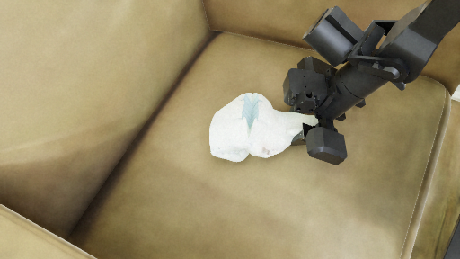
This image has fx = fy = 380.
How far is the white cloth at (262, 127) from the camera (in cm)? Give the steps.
Actual span ≈ 10.8 cm
Endpoints: (258, 93), (267, 157)
Apparent span = √((267 - 258)² + (157 - 93)²) = 65 px
Distance = focal length · actual span / apparent span = 380 · 10.8 / 65 = 63.1 cm
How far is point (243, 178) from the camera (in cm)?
64.8
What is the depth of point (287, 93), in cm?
55.8
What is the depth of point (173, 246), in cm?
62.1
